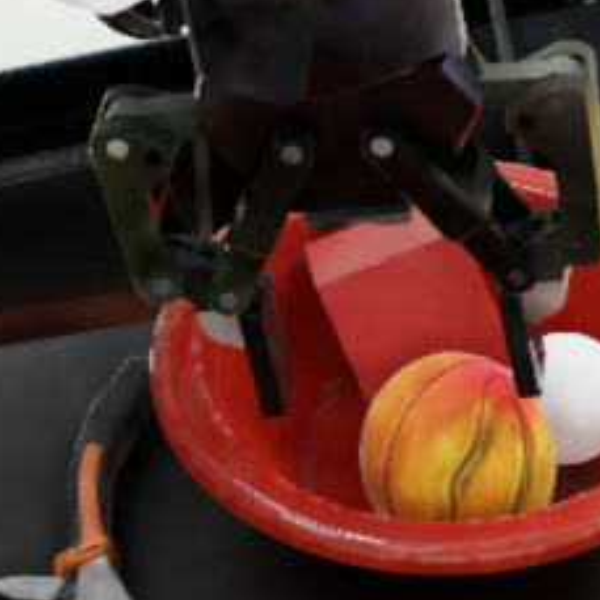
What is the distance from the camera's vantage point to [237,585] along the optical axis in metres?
1.180

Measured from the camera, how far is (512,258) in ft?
3.624

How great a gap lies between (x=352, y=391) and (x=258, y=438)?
2.07 inches

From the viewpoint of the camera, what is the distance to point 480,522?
1122 millimetres

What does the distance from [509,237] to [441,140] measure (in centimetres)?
3.6

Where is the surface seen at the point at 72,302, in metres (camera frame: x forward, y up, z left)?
(2.347, -0.002, 0.135)

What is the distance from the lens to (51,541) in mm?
1196

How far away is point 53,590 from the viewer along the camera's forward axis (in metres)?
1.165

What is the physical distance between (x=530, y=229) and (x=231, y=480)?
11.4cm

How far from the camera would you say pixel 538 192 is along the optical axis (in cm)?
122.7

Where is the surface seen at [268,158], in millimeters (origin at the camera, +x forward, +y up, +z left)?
(1093, 39, 9)

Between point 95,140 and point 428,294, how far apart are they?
134 millimetres

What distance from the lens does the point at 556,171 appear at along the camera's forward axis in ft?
3.564

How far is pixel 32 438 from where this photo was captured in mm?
1229

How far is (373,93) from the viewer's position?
1.083m

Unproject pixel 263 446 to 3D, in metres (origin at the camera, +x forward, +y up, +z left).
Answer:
(1.198, -0.044, 0.011)
